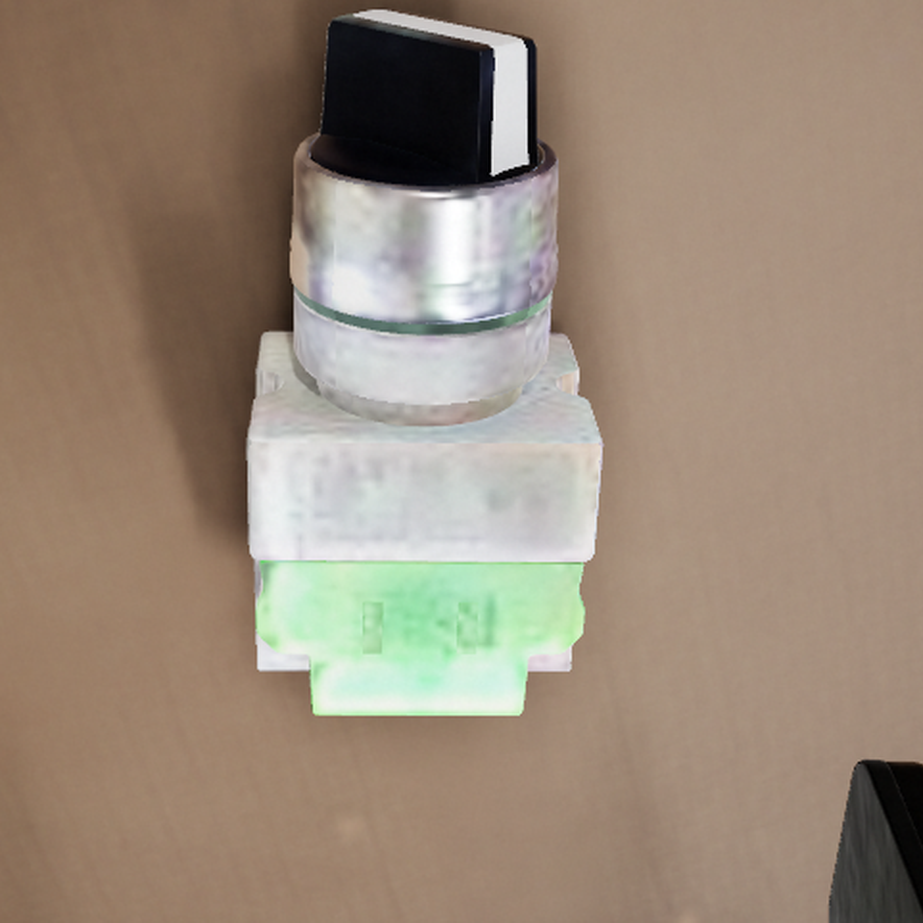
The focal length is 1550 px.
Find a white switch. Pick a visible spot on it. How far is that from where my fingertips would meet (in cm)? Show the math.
Where the fingertips would meet: pixel (398, 768), depth ≈ 14.9 cm
White switch: pixel (411, 283), depth ≈ 15.3 cm
Ahead = object depth - fingertip depth = 15.3 - 14.9 = 0.4 cm
Right of the fingertips ≈ 0.1 cm
Down from the fingertips ≈ -4.7 cm
Total distance = √(ahead² + right² + down²) = √(0.4² + 0.1² + (-4.7)²) = 4.7 cm
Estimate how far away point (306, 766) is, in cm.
21.8
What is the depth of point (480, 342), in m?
0.157
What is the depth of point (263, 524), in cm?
16.3
